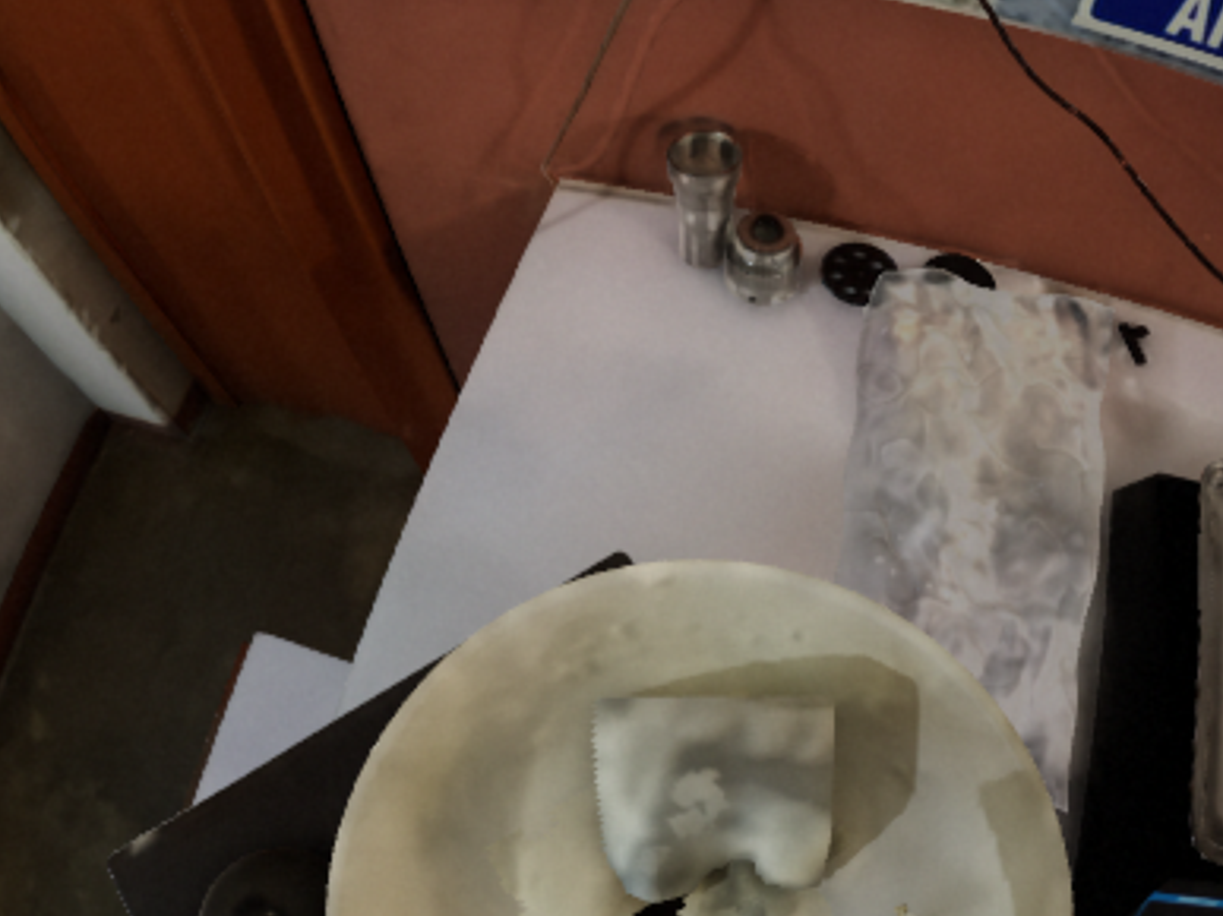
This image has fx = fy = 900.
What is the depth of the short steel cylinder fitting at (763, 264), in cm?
68.9
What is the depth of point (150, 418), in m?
1.622
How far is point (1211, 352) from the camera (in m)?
0.673
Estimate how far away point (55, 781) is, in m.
1.365
